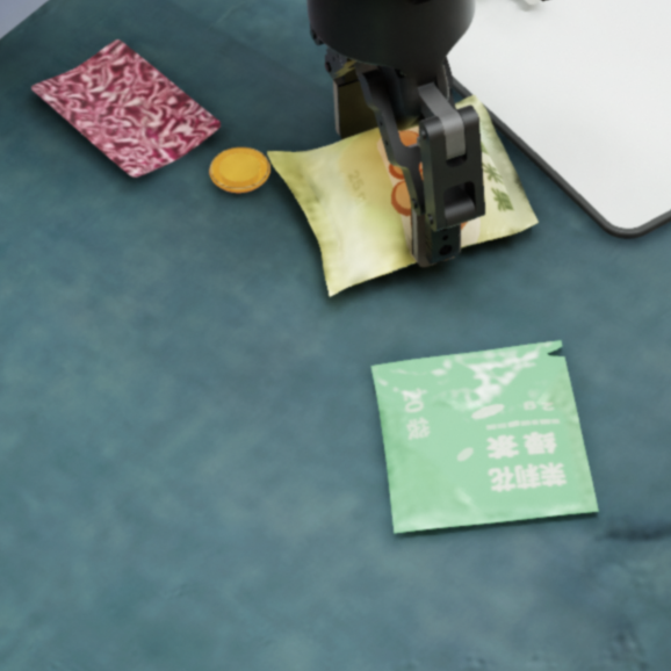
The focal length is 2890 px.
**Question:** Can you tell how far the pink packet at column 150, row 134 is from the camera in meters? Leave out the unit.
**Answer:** 1.42

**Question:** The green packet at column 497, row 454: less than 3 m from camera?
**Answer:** yes

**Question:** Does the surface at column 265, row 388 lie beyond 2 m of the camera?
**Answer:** no

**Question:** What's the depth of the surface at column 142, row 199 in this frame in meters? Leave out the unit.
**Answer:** 1.40

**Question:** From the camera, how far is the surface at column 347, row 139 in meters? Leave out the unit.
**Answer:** 1.39

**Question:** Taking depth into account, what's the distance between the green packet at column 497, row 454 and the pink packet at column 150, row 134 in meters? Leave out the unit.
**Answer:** 0.27

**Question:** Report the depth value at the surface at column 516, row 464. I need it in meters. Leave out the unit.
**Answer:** 1.27

